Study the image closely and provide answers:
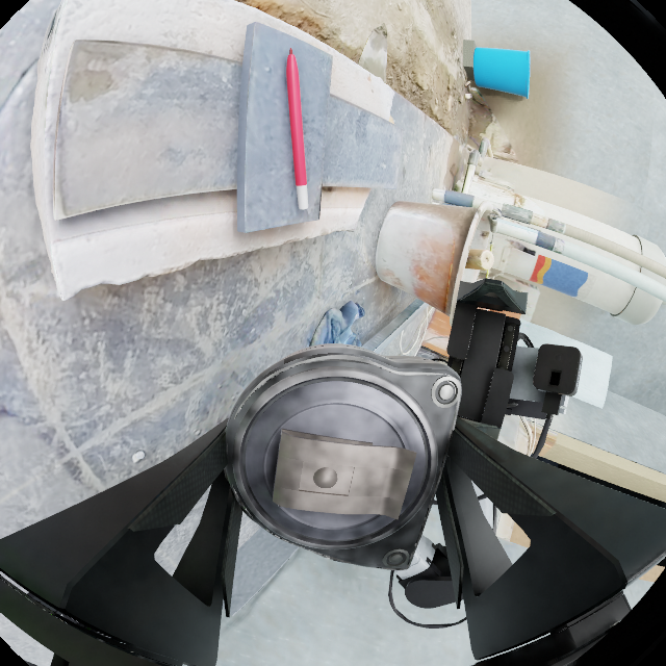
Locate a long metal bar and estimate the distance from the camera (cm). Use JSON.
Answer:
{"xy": [409, 317], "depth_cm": 80.2}

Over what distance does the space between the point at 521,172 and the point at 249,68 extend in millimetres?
1393

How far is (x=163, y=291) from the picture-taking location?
259mm

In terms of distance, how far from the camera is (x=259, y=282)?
369mm

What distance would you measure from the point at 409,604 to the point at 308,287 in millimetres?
668

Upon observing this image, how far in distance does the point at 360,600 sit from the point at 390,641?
4.54 inches

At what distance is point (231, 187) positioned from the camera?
0.186m

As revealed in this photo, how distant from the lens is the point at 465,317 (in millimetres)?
271

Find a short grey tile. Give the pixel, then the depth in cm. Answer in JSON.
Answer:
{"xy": [275, 180], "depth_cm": 20.4}

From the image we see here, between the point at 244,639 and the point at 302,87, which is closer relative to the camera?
the point at 302,87

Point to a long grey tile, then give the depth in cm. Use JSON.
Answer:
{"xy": [121, 150], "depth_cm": 11.4}

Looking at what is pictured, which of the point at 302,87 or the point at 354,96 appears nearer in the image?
the point at 302,87

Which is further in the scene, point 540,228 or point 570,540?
point 540,228

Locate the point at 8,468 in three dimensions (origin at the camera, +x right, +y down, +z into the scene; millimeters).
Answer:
(-283, 118, 144)

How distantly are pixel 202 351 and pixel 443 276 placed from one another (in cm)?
41.3

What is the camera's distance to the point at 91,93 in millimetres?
84

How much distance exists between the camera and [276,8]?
10.70 inches

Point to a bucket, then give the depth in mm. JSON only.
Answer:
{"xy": [409, 256], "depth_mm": 561}

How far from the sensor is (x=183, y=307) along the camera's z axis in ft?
0.936

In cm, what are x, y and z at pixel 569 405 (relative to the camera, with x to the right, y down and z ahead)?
(103.0, 31.5, 105.2)

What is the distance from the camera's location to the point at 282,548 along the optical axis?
1.854 feet

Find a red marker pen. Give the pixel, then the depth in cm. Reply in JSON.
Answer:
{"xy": [295, 96], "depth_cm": 17.4}
